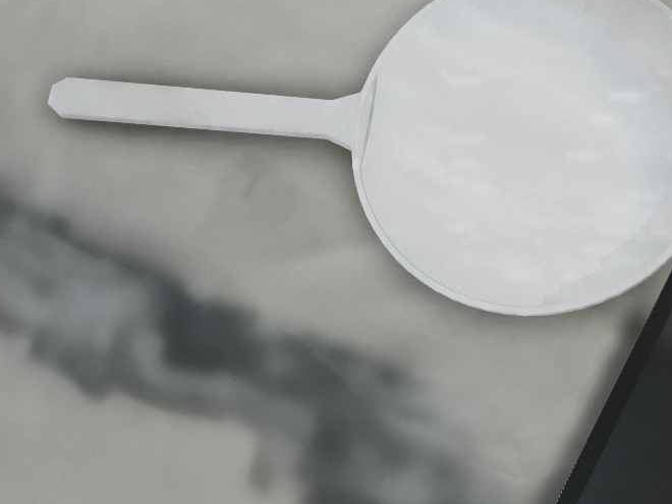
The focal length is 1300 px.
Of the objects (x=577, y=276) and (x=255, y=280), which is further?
(x=255, y=280)

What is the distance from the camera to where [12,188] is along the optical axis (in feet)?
1.472

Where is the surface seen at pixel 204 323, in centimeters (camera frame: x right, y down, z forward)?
(-4.3, 2.3, 42.9)

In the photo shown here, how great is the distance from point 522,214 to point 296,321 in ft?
0.268

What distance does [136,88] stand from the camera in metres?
0.444

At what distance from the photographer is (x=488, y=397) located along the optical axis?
414mm

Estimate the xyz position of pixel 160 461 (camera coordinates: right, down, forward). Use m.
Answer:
(-0.056, 0.066, 0.419)

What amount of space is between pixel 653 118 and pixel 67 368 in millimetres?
206

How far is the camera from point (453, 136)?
0.434 m

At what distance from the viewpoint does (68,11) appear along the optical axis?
0.465 metres

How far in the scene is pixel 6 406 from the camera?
0.428m

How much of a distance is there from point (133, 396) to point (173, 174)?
7.6 cm

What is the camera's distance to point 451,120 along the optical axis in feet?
1.426

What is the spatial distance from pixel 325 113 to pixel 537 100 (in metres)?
0.072

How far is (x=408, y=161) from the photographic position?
42.8 cm
